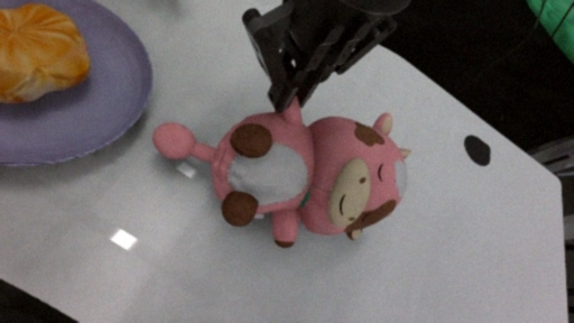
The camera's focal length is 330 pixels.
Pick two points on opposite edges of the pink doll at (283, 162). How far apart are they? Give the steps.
True span ≈ 12.8 cm
Endpoints: (277, 112), (293, 244)
Span in pixels = sqrt((293 - 277)^2 + (244 - 112)^2) = 133 px
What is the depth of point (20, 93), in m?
0.273
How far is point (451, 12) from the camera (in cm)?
79.7
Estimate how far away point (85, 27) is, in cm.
35.2
